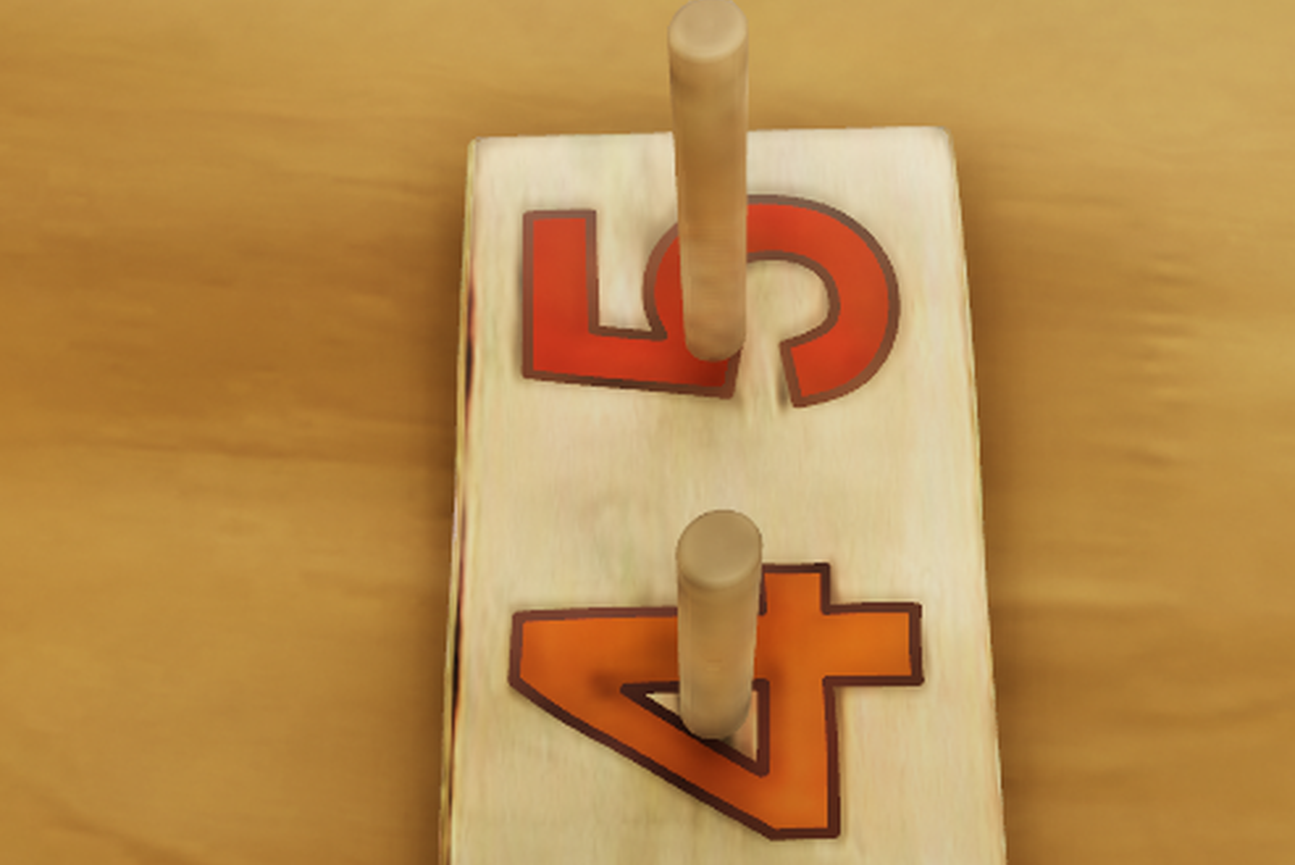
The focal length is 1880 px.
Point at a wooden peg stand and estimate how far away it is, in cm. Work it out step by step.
Position in the image: (797, 842)
Edge pixels: (452, 550), (984, 550)
Span in the image = 984 - 452 = 532 px
True span ≈ 5.4 cm
Depth = focal length * true span / span in the image = 1880 * 5.4 / 532 = 19.1 cm
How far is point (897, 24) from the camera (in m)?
0.231
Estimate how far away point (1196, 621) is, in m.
0.201
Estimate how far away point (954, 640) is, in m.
0.188
